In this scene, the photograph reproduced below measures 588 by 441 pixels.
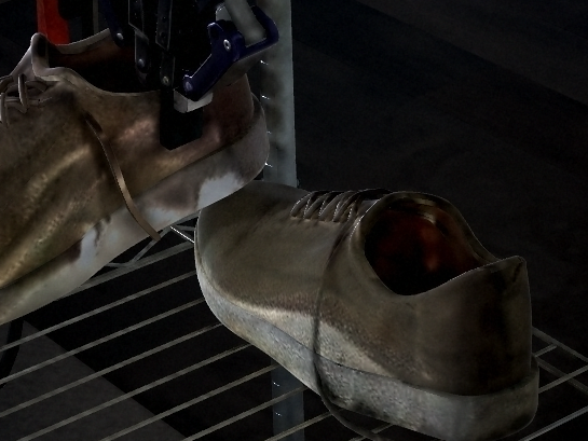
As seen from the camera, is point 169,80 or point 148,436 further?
point 148,436

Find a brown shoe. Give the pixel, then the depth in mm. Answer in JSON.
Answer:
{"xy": [363, 284], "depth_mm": 1220}

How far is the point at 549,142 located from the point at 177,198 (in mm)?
1709

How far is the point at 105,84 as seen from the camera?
3.877ft

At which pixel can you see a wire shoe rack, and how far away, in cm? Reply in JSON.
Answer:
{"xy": [292, 437], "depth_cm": 157.4}

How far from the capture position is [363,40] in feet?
10.15

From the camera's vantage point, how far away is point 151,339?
7.932ft

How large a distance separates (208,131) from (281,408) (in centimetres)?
46.0

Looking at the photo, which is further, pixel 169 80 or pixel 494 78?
pixel 494 78

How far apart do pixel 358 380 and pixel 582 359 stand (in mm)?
149

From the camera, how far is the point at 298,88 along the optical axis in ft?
9.72

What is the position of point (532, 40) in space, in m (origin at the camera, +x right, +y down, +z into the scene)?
(0.338, -0.256, 3.077)

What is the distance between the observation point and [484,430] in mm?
1209

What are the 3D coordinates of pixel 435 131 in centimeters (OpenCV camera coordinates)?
(18.5, -11.7, 284.1)

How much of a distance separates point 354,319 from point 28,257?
0.22 m

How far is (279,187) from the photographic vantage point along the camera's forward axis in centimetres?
136.9

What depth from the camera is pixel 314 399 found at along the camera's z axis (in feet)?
7.56

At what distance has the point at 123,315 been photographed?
8.081ft

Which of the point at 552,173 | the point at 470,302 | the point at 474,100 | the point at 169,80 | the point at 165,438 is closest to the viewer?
the point at 169,80
